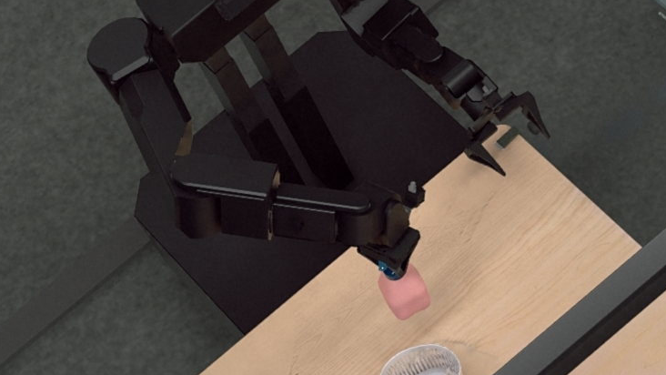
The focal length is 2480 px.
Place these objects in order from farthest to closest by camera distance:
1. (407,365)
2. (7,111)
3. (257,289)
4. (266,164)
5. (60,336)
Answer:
1. (7,111)
2. (60,336)
3. (257,289)
4. (407,365)
5. (266,164)

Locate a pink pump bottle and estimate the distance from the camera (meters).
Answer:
(408, 302), 4.140 meters

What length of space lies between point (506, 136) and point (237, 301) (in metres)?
0.730

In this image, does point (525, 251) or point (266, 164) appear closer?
point (266, 164)

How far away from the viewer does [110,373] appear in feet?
17.001

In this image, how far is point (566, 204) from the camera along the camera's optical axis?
172.25 inches

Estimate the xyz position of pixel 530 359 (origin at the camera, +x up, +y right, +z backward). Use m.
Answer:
(-0.179, 0.206, -2.578)

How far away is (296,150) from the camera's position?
5.044 meters

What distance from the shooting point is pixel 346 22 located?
4.536m

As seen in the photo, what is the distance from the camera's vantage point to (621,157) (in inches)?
201.25

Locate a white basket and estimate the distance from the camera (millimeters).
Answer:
(441, 374), 4267 millimeters

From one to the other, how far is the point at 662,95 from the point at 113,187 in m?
1.212

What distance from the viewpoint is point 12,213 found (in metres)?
5.462

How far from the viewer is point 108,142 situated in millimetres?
5489

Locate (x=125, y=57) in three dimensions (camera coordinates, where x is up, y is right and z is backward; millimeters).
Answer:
(217, -348, -4151)

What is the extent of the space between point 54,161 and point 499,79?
39.87 inches

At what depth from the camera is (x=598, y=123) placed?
5.170 m

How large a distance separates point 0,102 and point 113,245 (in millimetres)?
525

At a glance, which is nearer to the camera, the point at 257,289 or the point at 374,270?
the point at 374,270
